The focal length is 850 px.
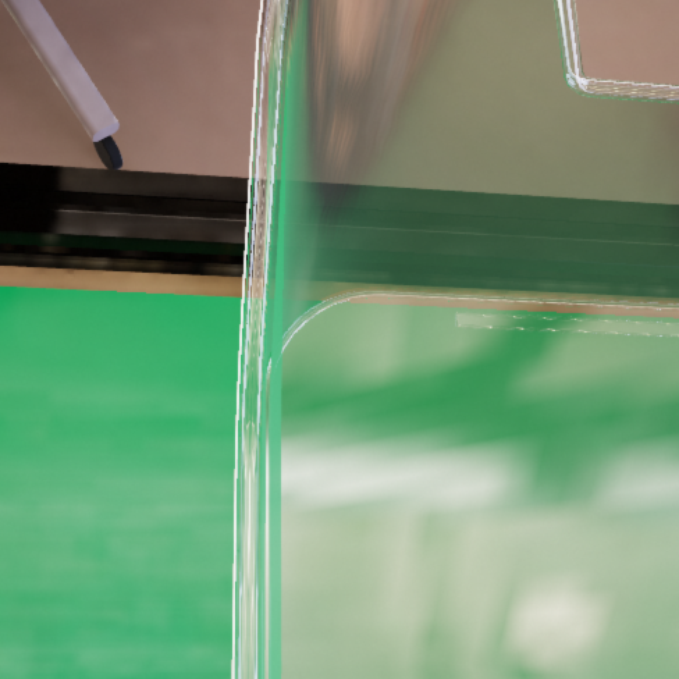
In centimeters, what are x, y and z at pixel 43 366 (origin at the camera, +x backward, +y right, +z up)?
(-21.0, -7.5, -0.7)

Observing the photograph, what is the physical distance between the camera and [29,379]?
8.18 inches

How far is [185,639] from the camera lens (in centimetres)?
19.3

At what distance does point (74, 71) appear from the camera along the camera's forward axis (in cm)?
110.8

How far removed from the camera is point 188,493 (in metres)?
0.206

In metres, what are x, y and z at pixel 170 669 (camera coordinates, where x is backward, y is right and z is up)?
(-0.189, -0.039, -0.076)

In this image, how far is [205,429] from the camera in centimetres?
21.3

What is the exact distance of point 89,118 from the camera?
110.0 cm

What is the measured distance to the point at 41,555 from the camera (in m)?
0.193

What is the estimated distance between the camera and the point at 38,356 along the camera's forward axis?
0.691 ft

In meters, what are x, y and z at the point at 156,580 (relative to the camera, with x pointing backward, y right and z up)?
(-0.196, -0.044, -0.058)

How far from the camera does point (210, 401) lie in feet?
0.707
